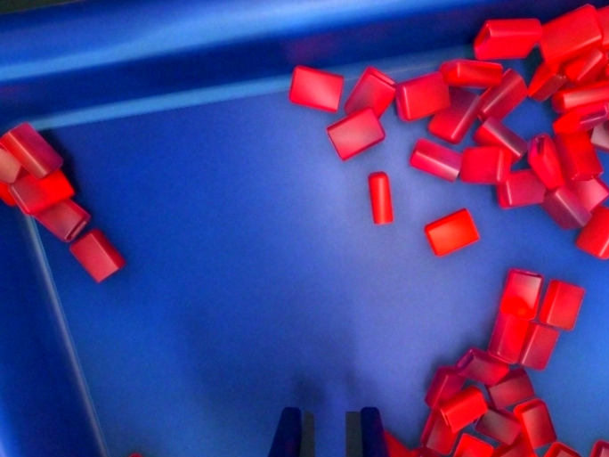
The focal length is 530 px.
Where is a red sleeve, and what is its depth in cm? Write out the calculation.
Position in the image: (466, 409)
Opposite edges: (444, 421), (483, 395)
Apparent size = √((483 − 444)² + (421 − 395)²) = 47 px
Real size ≈ 1.2 cm
Depth = focal length × real size ÷ apparent size = 530 × 1.2 ÷ 47 = 13.5 cm
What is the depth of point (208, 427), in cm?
14.4
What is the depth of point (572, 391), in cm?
14.0
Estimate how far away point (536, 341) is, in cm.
13.0
